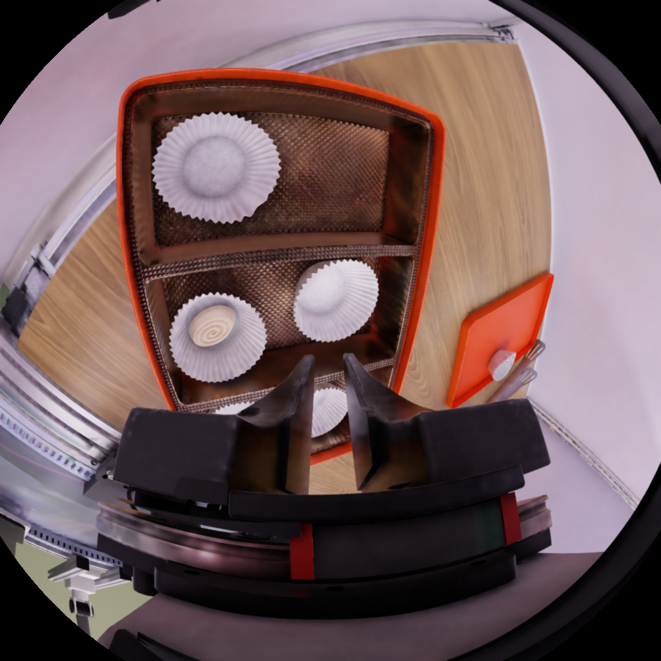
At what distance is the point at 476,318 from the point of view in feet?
1.127

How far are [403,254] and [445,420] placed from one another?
17.6 cm

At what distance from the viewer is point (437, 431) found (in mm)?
33

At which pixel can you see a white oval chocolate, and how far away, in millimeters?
(223, 323), 188 millimeters

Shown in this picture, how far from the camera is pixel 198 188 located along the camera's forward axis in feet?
0.487

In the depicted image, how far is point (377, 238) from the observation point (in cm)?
19.8

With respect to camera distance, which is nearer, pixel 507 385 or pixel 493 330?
pixel 493 330

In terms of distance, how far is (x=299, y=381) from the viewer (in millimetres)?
105

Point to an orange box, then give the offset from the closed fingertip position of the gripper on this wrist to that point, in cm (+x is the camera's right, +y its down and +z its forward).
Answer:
[275,74], offset (-2.7, -14.5, -5.2)

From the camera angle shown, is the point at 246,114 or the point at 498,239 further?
the point at 498,239

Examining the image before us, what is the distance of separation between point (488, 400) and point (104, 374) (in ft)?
2.356

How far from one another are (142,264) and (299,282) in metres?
0.117

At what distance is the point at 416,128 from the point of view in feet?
0.507

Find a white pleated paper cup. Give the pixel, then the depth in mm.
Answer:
(330, 295), 236 mm

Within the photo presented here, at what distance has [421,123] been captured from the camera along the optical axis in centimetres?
14.5

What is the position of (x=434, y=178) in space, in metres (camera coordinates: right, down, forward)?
(0.076, -0.111, 0.165)

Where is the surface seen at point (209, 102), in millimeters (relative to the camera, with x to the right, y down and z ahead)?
(-72, -135, 107)

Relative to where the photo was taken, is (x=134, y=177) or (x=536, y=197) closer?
(x=134, y=177)

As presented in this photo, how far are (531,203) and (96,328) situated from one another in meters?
0.568

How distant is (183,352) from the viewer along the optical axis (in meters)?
0.182
